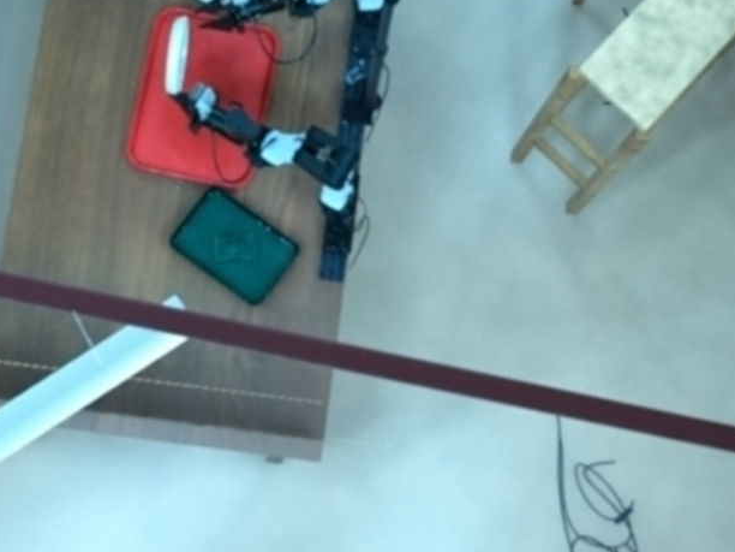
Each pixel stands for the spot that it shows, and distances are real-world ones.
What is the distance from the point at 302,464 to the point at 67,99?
4.153ft

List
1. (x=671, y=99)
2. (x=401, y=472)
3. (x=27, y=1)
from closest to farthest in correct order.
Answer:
(x=27, y=1) → (x=671, y=99) → (x=401, y=472)

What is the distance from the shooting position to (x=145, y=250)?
12.775 ft

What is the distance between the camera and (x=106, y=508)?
14.857 feet

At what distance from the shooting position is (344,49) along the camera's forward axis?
4.027 meters

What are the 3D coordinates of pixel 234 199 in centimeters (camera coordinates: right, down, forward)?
(-31.2, -18.1, 388.9)

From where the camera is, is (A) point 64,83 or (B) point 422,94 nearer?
(A) point 64,83

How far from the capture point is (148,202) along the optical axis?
3915 millimetres

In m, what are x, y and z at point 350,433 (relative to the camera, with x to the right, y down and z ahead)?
(-0.049, 0.442, 4.625)

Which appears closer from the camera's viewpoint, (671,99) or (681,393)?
(671,99)

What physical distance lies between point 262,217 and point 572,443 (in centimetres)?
127.5

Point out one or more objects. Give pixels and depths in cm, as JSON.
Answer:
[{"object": "plate", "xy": [175, 72], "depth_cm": 368.8}, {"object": "dark tray", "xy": [196, 237], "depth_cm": 389.8}]

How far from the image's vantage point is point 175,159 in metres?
3.937

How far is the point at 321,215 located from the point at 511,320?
38.45 inches

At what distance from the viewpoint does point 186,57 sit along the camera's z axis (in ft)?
13.074

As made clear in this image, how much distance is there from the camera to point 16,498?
451.2 cm

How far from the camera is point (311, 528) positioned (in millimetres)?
4567

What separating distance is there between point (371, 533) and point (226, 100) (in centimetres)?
133.5
